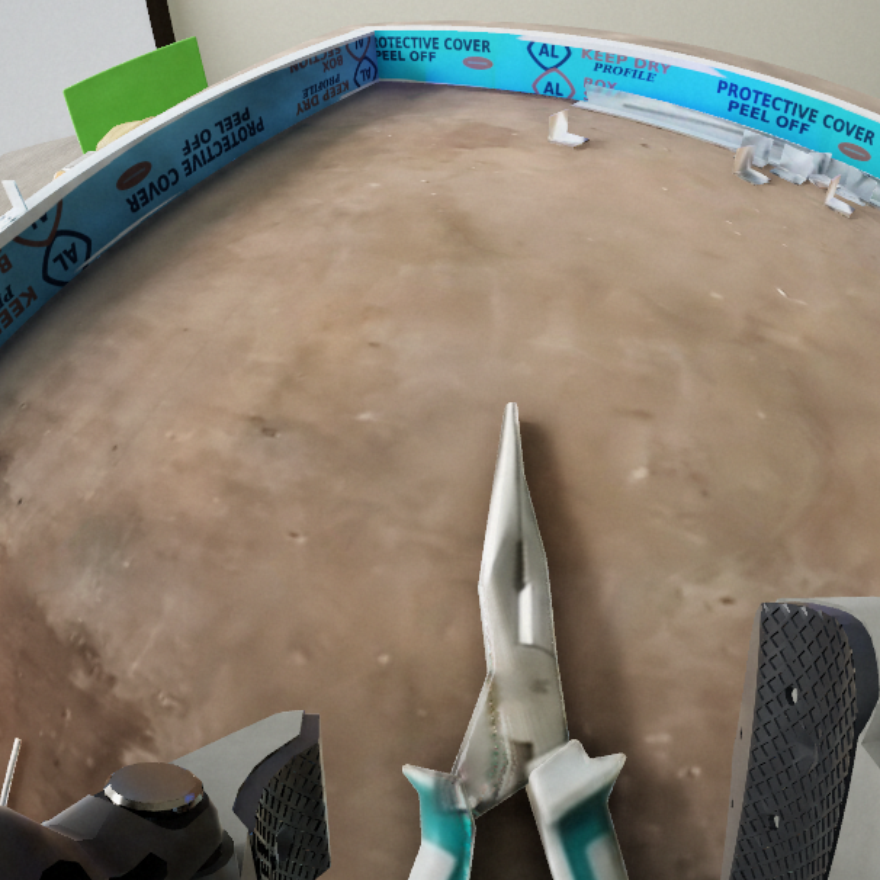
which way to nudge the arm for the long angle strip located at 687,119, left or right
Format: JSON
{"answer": "right"}

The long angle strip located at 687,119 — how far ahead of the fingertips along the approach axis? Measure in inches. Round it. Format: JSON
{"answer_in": 9}

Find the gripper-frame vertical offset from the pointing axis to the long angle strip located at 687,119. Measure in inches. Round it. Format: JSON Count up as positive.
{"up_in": 13}

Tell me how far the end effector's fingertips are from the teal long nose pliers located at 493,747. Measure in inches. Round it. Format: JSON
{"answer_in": 1}

